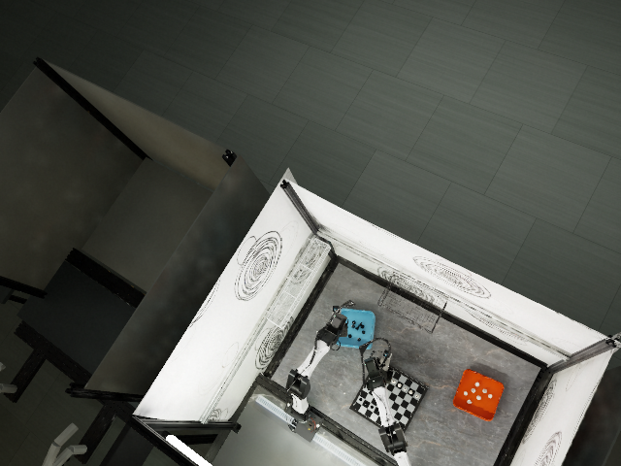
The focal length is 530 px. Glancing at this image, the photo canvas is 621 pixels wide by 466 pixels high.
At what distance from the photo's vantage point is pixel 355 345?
2.704 metres

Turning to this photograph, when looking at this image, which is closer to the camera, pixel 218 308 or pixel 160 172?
pixel 218 308

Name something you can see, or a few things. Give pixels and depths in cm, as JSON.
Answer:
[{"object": "orange tray", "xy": [484, 409], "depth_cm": 246.8}]

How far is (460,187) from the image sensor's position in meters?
3.657

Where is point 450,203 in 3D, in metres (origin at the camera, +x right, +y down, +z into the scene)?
(0.959, -0.202, 3.636)

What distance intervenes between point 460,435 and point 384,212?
5.495 ft

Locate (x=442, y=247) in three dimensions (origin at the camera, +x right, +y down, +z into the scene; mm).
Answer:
(884, 94, 3547)

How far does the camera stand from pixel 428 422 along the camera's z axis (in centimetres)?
250.8

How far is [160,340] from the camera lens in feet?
7.399

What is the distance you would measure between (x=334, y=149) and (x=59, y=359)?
2.311 metres

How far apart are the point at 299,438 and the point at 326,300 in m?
0.698

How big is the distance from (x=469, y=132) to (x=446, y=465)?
2287mm

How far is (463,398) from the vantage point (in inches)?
98.58

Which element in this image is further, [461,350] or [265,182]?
[265,182]

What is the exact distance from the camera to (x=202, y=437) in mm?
3181

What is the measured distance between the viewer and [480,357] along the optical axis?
255.1 cm

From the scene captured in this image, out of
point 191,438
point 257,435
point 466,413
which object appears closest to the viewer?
point 466,413

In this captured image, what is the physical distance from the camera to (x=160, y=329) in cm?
221.8
